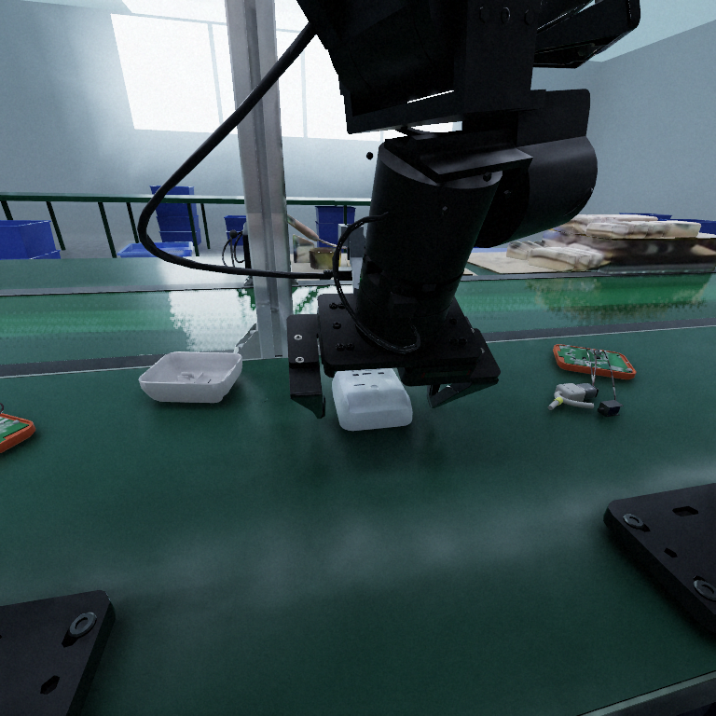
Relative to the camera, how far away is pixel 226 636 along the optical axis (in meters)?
0.164

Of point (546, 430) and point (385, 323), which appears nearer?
point (385, 323)

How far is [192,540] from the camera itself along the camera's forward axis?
8.17 inches

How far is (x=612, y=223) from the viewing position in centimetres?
91.9

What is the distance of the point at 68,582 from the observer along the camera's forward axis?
184 millimetres

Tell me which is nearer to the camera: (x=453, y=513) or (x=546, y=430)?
(x=453, y=513)

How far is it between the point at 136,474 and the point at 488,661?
9.44 inches

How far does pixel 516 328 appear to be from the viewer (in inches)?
21.74

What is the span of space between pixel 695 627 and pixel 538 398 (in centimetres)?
20.6

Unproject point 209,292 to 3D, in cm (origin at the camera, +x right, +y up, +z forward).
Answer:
(-28.8, 12.7, 69.6)

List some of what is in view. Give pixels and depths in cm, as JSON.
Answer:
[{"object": "green circuit board", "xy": [617, 361], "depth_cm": 41.8}, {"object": "white housing", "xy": [189, 370], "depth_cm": 38.1}]

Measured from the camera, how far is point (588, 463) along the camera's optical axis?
273mm

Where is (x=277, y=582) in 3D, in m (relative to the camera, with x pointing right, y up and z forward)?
(-0.042, -0.117, 0.187)

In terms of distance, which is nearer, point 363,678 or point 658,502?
point 363,678

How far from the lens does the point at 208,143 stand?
0.161m

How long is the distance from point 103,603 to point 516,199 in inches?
10.59

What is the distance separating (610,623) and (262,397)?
290mm

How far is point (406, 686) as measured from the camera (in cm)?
14.9
